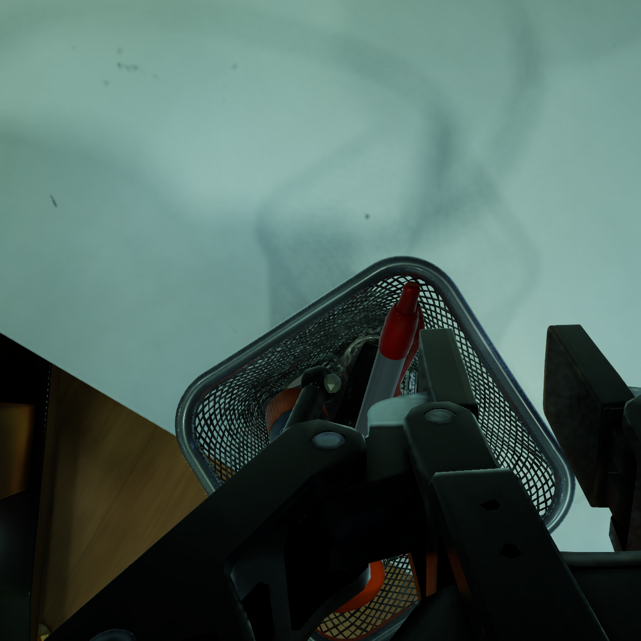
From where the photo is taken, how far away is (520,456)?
10.33 inches

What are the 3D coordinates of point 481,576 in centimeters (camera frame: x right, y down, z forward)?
(1.8, 2.8, 8.3)

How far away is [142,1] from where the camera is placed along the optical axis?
35.7 cm

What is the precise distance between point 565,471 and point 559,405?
8.4 cm

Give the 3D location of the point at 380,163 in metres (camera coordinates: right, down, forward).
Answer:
(0.027, -0.072, 0.351)

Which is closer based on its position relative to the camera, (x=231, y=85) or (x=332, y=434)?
(x=332, y=434)

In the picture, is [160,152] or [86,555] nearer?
[160,152]

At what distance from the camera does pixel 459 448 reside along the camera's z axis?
0.12 m

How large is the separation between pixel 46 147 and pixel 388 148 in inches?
6.17

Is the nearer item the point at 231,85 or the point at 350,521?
the point at 350,521

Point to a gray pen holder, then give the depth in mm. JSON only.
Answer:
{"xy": [388, 267], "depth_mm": 236}

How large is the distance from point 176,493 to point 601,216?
0.84 meters

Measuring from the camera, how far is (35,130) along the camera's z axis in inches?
13.91

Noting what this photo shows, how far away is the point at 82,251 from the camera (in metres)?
0.35

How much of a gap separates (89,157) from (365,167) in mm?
127

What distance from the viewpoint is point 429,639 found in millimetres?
85

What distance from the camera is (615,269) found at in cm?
34.7

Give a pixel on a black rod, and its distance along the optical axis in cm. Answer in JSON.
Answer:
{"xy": [311, 381], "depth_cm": 30.4}

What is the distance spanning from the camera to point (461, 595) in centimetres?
8.7
